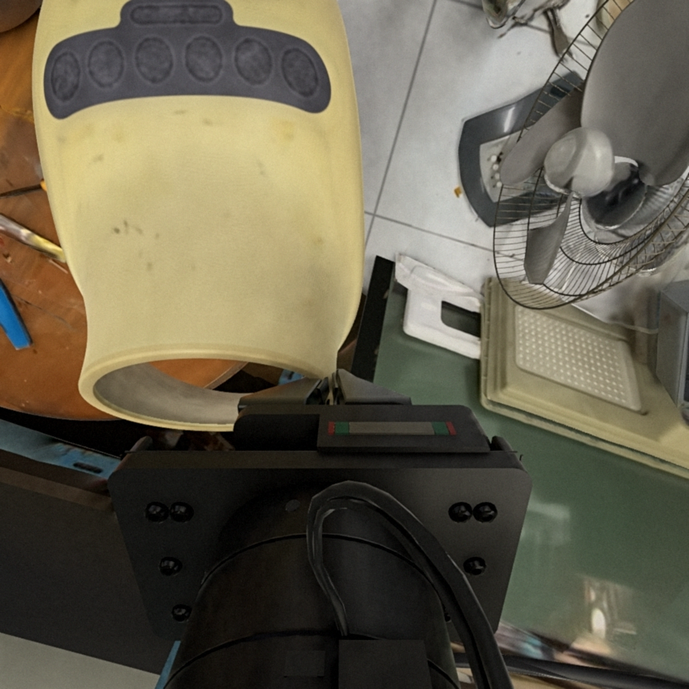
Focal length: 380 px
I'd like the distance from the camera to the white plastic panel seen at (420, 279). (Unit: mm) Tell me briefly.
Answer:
The depth is 924 millimeters.
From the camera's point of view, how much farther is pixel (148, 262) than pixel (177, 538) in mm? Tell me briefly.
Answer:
It's 48 millimeters farther away.
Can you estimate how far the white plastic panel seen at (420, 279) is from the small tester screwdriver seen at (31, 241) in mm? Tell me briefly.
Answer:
My estimate is 762 millimeters.
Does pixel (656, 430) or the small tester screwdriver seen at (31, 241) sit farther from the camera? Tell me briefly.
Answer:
Pixel (656, 430) is further.
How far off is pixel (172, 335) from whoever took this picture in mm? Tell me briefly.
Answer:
Its depth is about 131 millimeters.
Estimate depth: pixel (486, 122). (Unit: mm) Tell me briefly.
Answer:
The depth is 763 millimeters.
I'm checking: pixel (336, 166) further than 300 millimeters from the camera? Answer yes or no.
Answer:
no
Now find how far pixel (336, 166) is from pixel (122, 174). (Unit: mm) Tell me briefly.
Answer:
Estimated: 88 millimeters.
